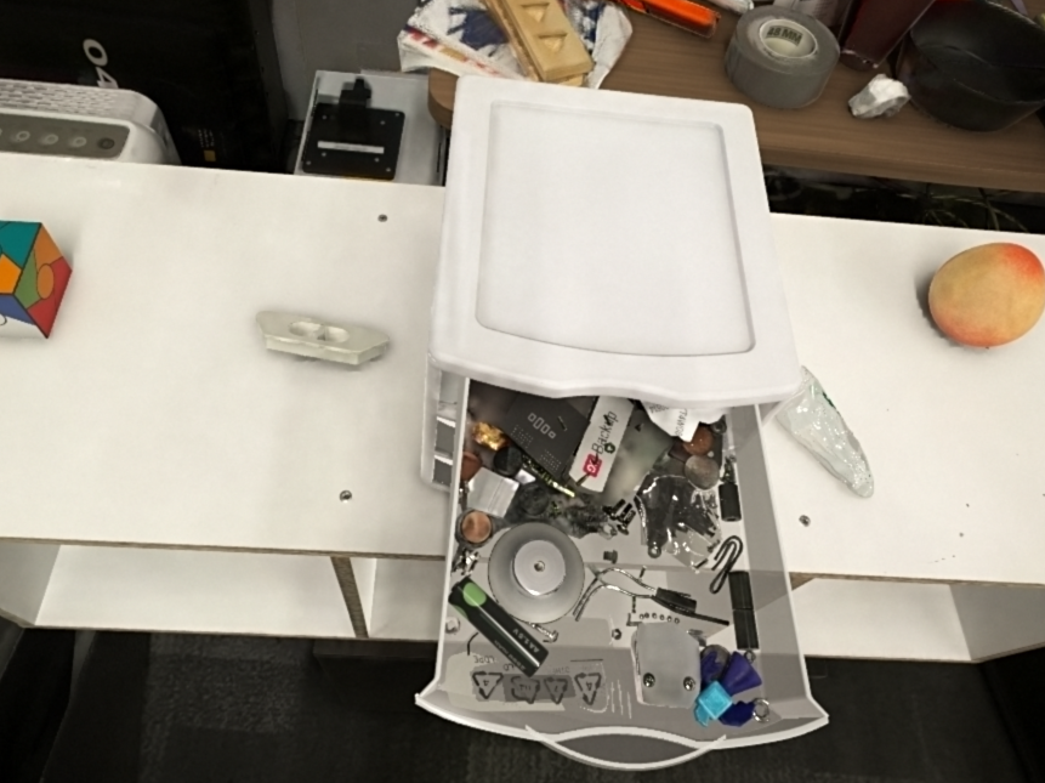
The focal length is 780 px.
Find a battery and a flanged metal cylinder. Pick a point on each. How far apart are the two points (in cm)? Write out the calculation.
Battery: at (469, 591), depth ≈ 34.8 cm
Flanged metal cylinder: at (550, 576), depth ≈ 35.3 cm
Gap in the image plane ≈ 3.7 cm
Depth gap = 35.3 - 34.8 = 0.5 cm
Straight-line distance = sqrt(gap in the image plane^2 + depth gap^2) = sqrt(3.7^2 + 0.5^2) = 3.7 cm
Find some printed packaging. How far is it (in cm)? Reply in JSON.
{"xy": [464, 41], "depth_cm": 84.9}
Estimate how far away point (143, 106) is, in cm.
119.5
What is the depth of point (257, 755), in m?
1.073
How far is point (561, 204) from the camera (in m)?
0.419
